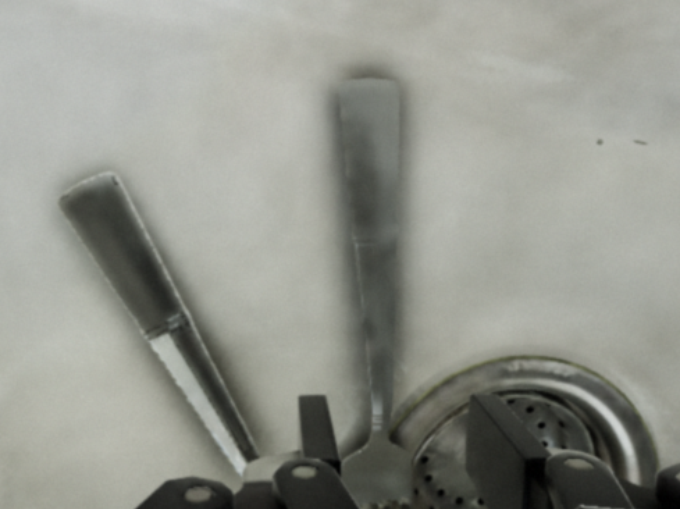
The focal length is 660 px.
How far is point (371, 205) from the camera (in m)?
0.213
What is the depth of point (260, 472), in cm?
12.7
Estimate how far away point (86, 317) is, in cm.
21.5
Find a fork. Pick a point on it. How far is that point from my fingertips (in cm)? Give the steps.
Where the fingertips would meet: pixel (394, 431), depth ≈ 16.7 cm
Fork: pixel (373, 164), depth ≈ 21.1 cm
Ahead = object depth - fingertip depth = 21.1 - 16.7 = 4.4 cm
Right of the fingertips ≈ -0.3 cm
Down from the fingertips ≈ -7.5 cm
Total distance = √(ahead² + right² + down²) = √(4.4² + (-0.3)² + (-7.5)²) = 8.7 cm
